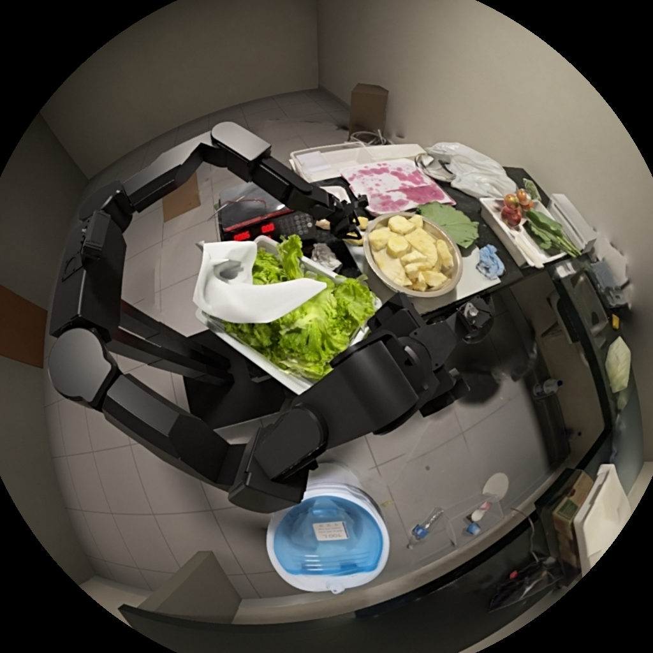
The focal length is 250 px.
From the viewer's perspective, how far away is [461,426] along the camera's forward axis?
1.461 meters

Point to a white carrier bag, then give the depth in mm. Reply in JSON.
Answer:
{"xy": [474, 169], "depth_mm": 799}

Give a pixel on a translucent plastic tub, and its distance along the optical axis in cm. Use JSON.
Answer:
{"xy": [361, 153], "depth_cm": 112.8}

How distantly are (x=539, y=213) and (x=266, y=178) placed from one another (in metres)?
1.178

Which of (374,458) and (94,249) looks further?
(374,458)

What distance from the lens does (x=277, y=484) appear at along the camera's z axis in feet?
0.876

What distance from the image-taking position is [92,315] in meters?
0.285

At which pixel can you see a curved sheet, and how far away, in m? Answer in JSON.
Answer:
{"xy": [226, 293], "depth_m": 0.507}

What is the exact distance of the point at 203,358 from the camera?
1.069m

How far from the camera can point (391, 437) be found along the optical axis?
1459 mm

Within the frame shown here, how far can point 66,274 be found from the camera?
0.915ft

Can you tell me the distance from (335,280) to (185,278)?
176.8 cm

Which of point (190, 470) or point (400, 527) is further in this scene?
point (400, 527)

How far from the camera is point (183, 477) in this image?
1343 millimetres

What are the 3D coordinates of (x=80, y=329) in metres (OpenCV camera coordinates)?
(-0.402, 0.005, 0.260)

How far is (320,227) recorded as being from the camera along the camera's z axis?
0.818 metres

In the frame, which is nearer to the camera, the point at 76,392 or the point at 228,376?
the point at 76,392

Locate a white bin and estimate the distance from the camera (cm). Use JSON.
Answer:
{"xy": [327, 530], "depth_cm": 65.6}

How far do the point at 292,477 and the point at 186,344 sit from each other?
80.5cm

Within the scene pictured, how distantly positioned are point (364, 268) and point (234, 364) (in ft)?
3.214

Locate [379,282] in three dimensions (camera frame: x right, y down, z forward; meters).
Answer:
(0.161, -0.134, 0.738)
